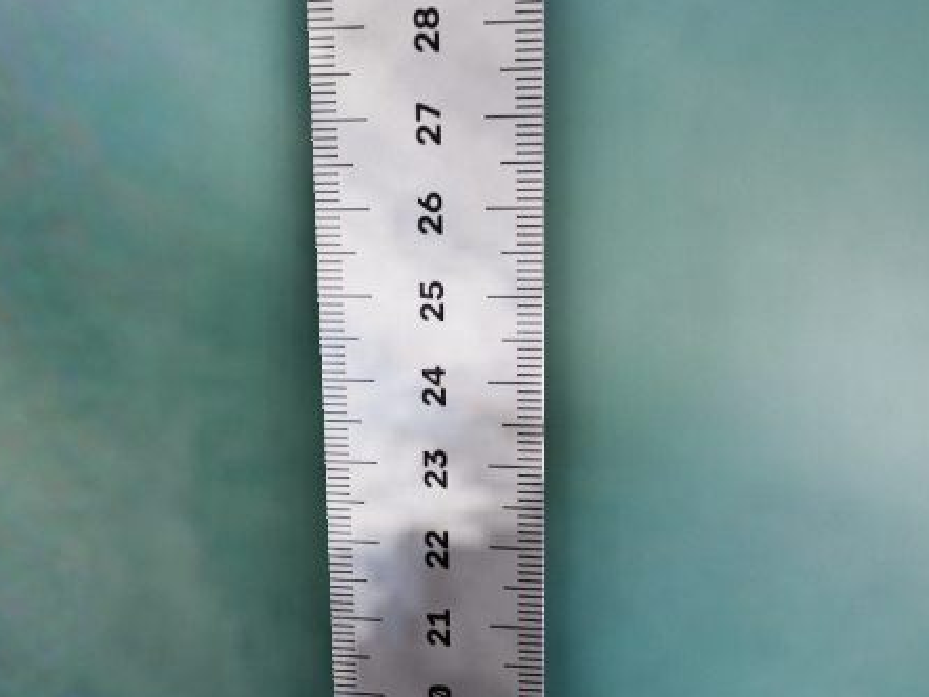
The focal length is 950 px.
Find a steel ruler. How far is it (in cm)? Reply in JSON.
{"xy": [406, 462], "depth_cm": 11.4}
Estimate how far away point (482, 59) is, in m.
0.105
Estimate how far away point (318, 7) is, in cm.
10.6
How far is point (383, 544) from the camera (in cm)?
11.6
